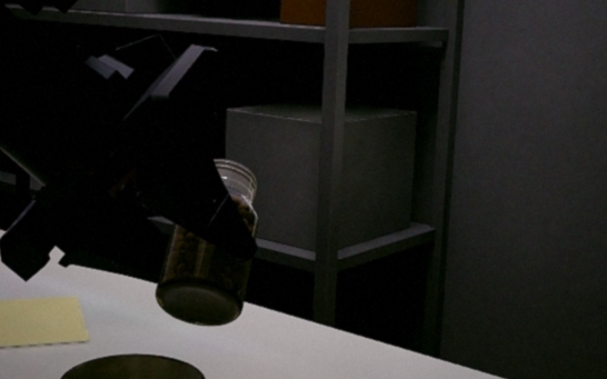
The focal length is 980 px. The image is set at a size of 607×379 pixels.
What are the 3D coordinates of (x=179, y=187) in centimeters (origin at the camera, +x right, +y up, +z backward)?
(-6.2, 0.1, -48.8)

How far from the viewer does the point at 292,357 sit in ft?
2.566

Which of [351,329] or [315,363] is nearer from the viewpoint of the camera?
[315,363]

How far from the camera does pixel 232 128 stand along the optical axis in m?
1.938

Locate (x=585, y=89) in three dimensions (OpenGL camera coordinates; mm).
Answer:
(538, 191, -1874)

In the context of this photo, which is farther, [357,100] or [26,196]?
[357,100]

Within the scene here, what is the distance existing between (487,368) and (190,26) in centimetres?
94.7

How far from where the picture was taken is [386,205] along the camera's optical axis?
6.507 feet

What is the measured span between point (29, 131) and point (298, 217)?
54.57 inches

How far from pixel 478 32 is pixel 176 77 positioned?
5.316 ft

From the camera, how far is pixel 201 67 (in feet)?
1.527

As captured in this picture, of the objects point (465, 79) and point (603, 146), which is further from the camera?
point (465, 79)

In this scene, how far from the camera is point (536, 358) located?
201.6 centimetres

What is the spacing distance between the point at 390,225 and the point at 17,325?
1.258 m

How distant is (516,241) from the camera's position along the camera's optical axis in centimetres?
200.8

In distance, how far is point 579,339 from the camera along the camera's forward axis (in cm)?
195.1

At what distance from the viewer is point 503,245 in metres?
2.028
